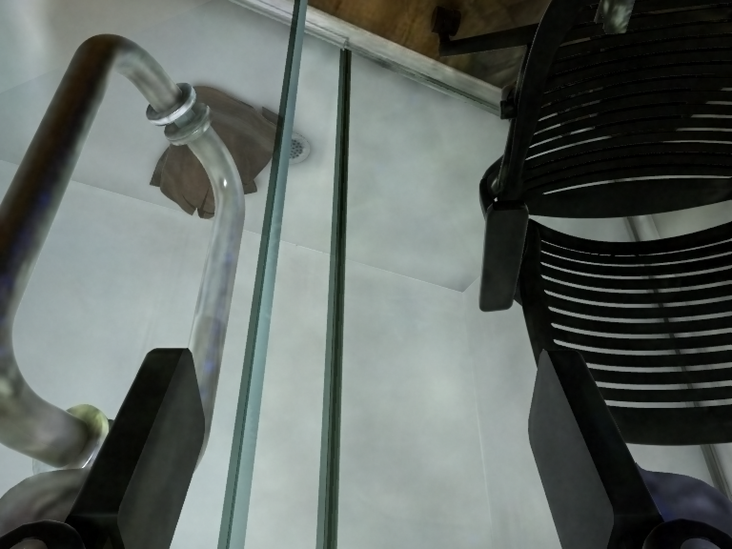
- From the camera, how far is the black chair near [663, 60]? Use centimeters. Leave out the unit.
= 86.6
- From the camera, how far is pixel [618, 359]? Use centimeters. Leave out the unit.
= 89.7
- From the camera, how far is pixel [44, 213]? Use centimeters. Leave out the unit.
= 22.6
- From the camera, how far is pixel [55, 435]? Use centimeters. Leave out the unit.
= 20.7
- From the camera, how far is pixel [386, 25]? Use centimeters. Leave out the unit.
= 131.1
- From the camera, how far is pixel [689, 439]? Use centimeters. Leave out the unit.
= 86.9
